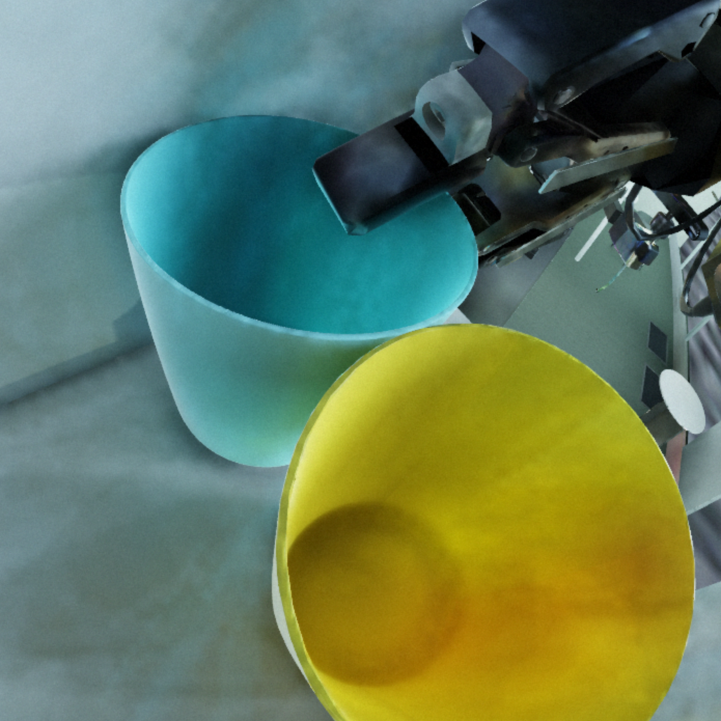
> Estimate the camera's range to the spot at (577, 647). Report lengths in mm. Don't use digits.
Sixty-nine millimetres.
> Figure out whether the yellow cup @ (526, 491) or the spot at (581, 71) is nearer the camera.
The spot at (581, 71).
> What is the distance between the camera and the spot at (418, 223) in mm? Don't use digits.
One hundred eleven millimetres.
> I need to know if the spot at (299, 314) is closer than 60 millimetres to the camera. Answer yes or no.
No.
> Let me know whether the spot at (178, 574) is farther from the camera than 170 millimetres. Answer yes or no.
No.
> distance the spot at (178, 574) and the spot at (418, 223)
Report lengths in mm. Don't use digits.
One hundred twenty millimetres.
